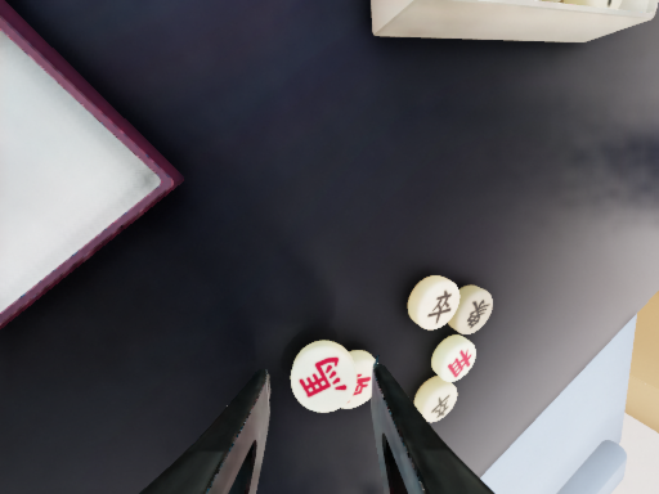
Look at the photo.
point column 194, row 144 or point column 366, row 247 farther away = point column 366, row 247
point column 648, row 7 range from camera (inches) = 4
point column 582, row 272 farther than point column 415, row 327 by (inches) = 2
